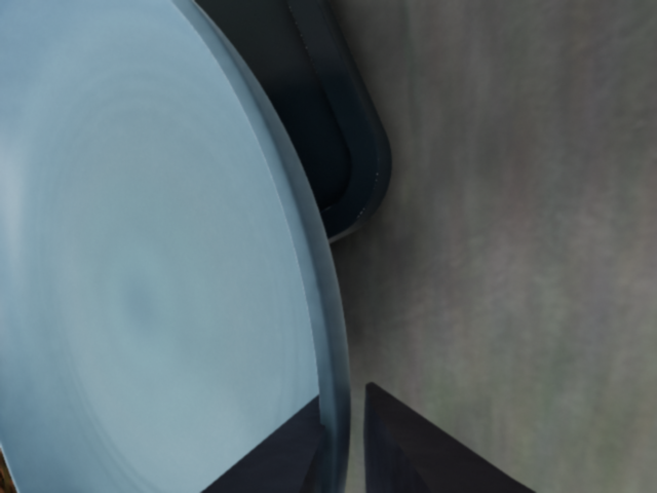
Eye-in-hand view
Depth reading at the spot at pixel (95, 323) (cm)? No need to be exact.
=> 16 centimeters
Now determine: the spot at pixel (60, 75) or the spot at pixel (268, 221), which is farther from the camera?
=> the spot at pixel (60, 75)
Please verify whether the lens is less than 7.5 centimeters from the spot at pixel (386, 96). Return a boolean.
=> false
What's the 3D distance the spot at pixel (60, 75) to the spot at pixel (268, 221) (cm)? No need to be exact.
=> 11 centimeters
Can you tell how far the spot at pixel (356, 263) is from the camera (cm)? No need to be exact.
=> 15 centimeters
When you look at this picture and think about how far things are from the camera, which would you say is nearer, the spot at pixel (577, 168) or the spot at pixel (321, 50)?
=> the spot at pixel (577, 168)
